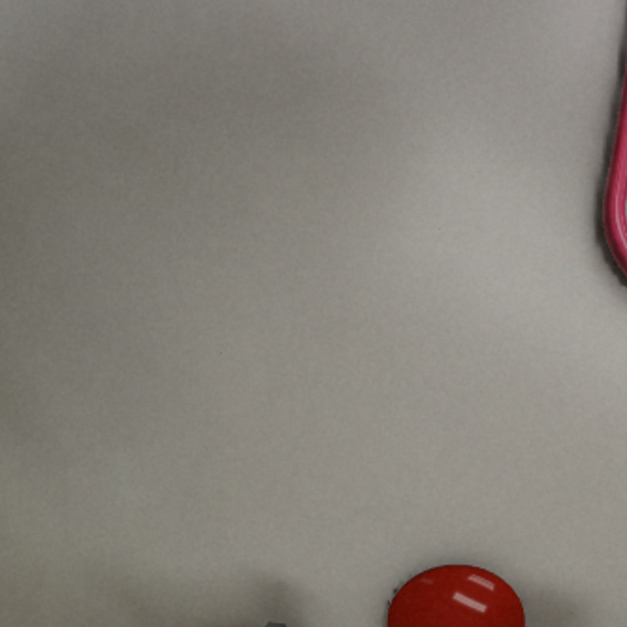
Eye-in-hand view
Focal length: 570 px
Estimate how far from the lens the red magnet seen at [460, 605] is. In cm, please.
~14.0 cm.
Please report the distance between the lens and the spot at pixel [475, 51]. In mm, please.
~154 mm.
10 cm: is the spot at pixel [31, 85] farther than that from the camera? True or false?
True.
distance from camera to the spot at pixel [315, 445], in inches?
~6.3 in.
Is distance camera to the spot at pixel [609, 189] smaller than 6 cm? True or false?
False.
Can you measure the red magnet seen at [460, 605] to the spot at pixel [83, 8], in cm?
~23.6 cm.
